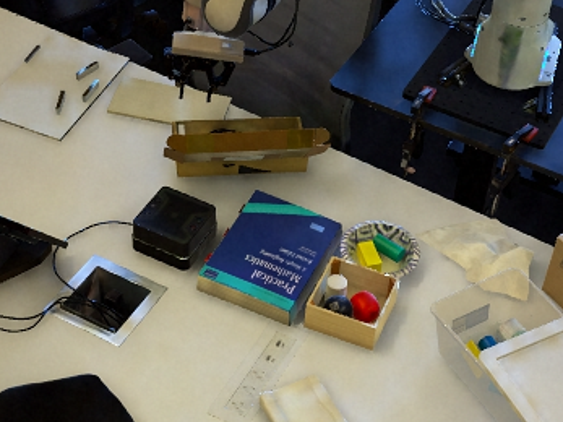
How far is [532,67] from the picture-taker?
244.3 cm

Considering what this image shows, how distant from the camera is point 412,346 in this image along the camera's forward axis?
2.233 m

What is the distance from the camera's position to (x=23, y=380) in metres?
2.135

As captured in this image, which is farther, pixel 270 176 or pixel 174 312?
pixel 270 176

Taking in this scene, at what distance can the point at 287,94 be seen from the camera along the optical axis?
287.4cm

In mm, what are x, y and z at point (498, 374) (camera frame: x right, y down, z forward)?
(358, 268, 2039)

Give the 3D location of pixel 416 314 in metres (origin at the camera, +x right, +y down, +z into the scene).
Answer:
(0.247, 0.189, 2.288)

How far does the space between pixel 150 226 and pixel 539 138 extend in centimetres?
76.6

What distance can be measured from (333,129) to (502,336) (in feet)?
2.565

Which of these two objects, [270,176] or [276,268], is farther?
[270,176]

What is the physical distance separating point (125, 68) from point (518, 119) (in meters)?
0.862

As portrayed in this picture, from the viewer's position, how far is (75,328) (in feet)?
7.285

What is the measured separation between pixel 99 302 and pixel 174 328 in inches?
8.99

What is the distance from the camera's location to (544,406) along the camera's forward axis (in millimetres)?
2006

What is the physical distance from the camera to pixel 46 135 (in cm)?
256.6

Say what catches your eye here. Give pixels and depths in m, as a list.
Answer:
- crumpled cloth (481,257): 2.360 m
- white board (60,60): 2.734 m
- blue book (278,257): 2.309 m

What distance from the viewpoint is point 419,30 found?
2660 mm

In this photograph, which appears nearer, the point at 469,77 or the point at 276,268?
the point at 276,268
